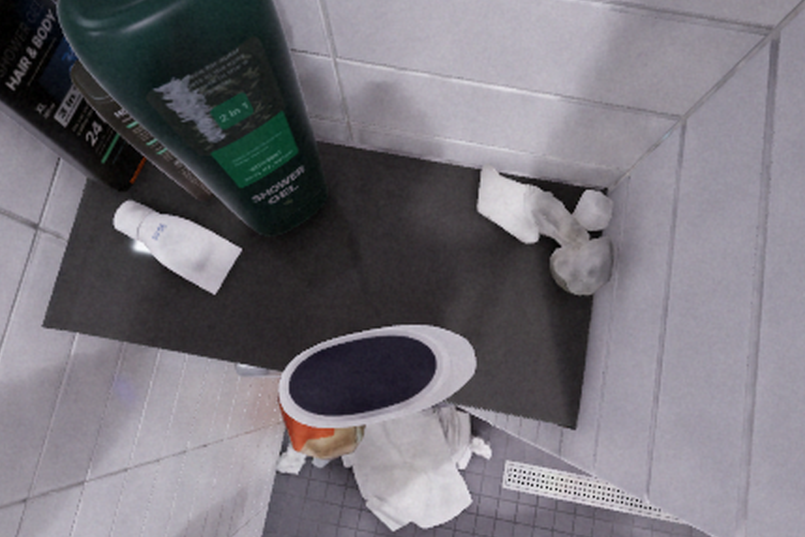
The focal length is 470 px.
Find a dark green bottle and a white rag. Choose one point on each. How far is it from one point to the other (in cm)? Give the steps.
Dark green bottle: pixel (175, 51), depth: about 18.8 cm
White rag: pixel (458, 445), depth: about 123.2 cm
Gap in the image plane: about 51.4 cm
Depth gap = 123.2 - 18.8 = 104.4 cm
Total distance = sqrt(gap in the image plane^2 + depth gap^2) = sqrt(51.4^2 + 104.4^2) = 116.4 cm
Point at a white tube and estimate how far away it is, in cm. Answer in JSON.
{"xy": [199, 263], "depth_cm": 38.5}
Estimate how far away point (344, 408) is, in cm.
15.4
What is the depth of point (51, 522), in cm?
44.4
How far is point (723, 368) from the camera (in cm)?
21.6
